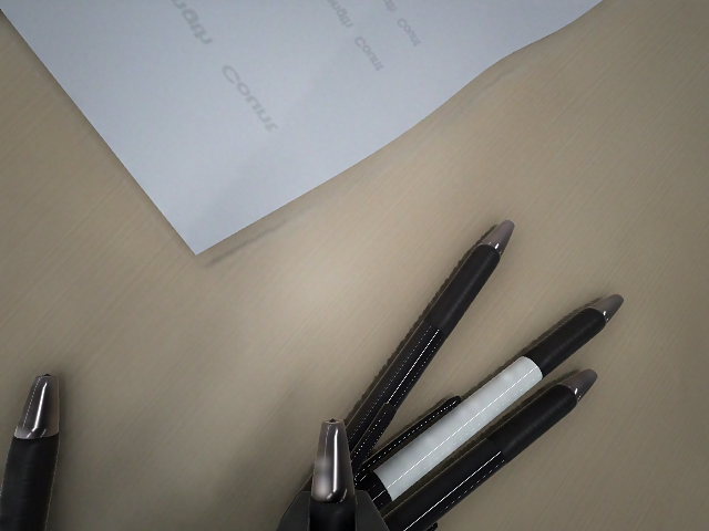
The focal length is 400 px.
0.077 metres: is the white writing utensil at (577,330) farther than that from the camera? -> Yes.
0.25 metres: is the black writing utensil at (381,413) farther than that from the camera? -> No.
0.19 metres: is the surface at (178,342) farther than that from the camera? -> No.
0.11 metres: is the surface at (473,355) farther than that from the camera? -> Yes.
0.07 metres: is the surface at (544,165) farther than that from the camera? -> Yes.
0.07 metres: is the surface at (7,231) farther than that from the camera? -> Yes.
